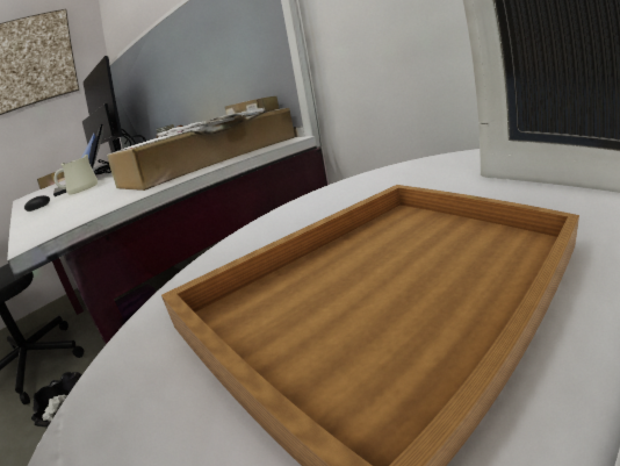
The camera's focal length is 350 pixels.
* **the long carton at column 193, row 149 ↔ the cream jug at column 81, row 177 distance:** 18in
* **lens-to-wooden tray at column 359, row 214 distance:** 11in
* **the long carton at column 193, row 149 camera depth:** 27in
* **measured distance the spot at pixel column 196, row 374 to the wooden tray at column 359, row 214:** 7in
* **straight-line distance the spot at pixel column 430, row 266 to the spot at pixel column 13, row 288:** 61in
* **the cream jug at column 81, row 177 camera distance:** 33in
* **the spot at pixel column 399, row 420 range from camera:** 4in
* **the spot at pixel column 555, row 356 camera range:** 5in
